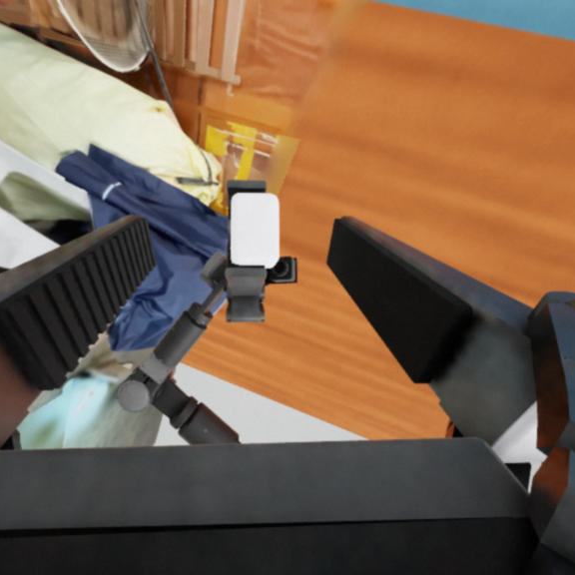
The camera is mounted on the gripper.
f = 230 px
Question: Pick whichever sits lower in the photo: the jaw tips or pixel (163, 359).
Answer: pixel (163, 359)

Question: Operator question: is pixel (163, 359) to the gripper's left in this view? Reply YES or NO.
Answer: YES

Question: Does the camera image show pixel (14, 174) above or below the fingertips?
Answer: above

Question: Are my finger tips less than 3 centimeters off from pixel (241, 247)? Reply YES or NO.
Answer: YES

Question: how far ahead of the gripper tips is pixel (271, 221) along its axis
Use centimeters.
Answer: 1.7 centimeters

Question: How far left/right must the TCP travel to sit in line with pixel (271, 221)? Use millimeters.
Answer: 15 millimeters to the right

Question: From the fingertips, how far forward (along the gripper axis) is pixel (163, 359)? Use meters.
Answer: 0.235 meters

